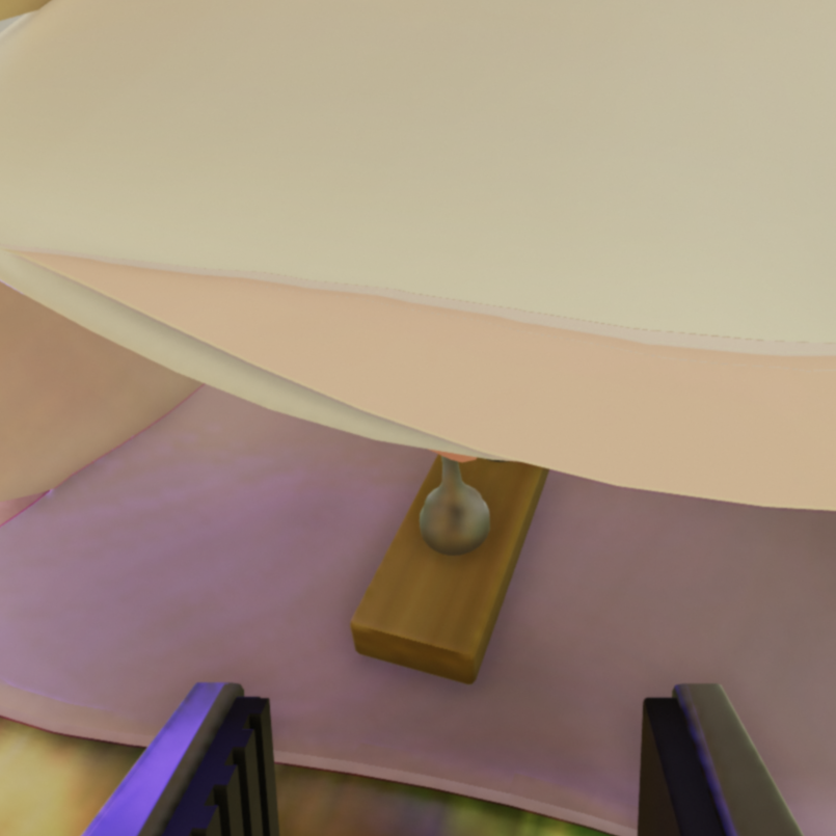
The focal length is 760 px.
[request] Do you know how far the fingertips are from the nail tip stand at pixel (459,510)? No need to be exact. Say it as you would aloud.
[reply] Four centimetres.
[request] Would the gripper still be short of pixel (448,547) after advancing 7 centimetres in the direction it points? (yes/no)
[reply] No.
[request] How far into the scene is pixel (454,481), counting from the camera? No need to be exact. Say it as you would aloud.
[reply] Eleven centimetres.
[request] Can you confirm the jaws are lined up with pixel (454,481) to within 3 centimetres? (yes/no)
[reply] Yes.
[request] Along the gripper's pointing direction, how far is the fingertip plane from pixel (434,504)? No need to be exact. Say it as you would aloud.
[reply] Four centimetres.
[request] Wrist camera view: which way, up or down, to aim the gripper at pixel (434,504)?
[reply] Up.
